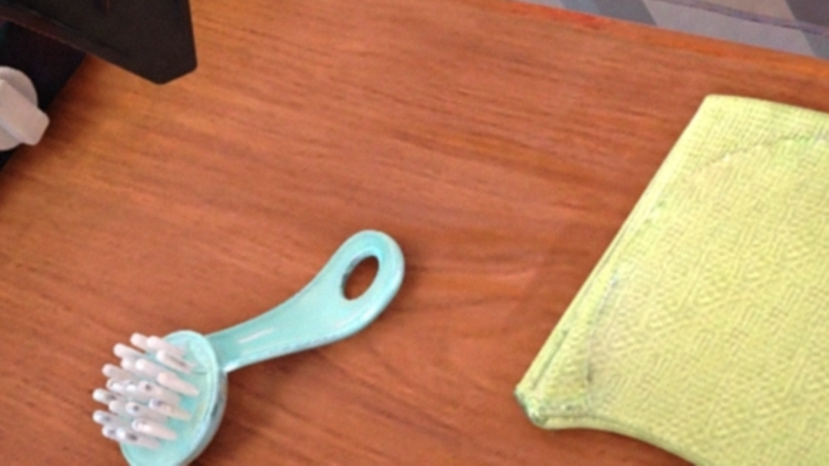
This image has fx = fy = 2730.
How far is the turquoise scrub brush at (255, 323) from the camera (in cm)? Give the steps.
Physical size ≈ 9.6 cm
Opposite edges: (109, 437), (376, 231)
Apparent size = sqrt((376 - 109)^2 + (437 - 231)^2) = 337 px
Depth = focal length * physical size / apparent size = 2730 * 9.6 / 337 = 77.8 cm
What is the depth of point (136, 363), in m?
0.75
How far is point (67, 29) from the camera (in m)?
0.69
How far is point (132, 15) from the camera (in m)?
0.71
